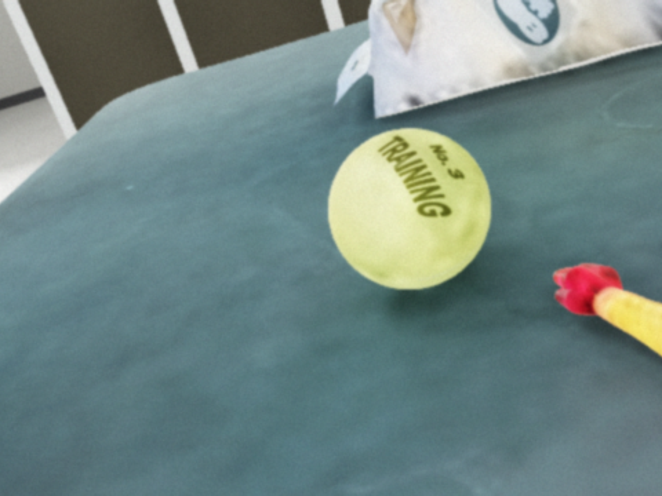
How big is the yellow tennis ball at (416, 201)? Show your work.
Real size ≈ 6.4 cm
Edges: (353, 265), (467, 151)
Apparent size = √((467 − 353)² + (265 − 151)²) = 161 px
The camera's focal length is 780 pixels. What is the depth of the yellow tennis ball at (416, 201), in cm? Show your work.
Depth = focal length × real size / apparent size = 780 × 6.4 / 161 = 31.0 cm
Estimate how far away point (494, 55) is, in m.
0.511
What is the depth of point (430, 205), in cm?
29.1
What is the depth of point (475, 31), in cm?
50.5
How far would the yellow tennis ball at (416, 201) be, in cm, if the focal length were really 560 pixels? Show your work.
Depth = focal length × real size / apparent size = 560 × 6.4 / 161 = 22.3 cm
